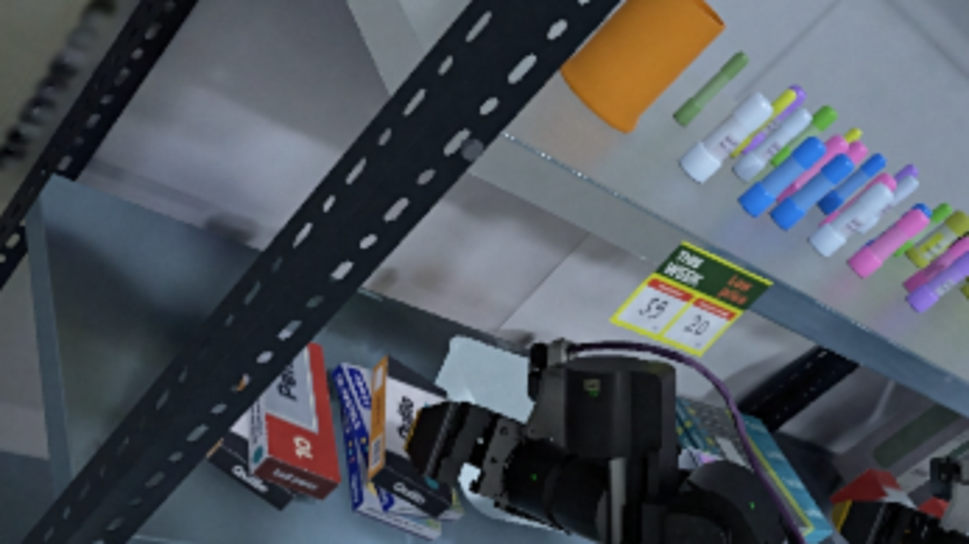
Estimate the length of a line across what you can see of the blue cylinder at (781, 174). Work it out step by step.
Physical span ~ 7.0 cm
Edges: (745, 209), (819, 139)
Span in pixels = sqrt((819 - 745)**2 + (209 - 139)**2) = 102 px
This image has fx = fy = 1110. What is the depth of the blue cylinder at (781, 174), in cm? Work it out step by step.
Depth = focal length * physical span / span in pixels = 1110 * 7.0 / 102 = 76.2 cm
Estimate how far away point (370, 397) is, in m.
1.003
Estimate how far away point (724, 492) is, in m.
0.694
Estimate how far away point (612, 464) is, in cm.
72.3
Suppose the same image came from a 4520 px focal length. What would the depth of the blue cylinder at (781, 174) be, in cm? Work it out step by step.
Depth = focal length * physical span / span in pixels = 4520 * 7.0 / 102 = 310.2 cm
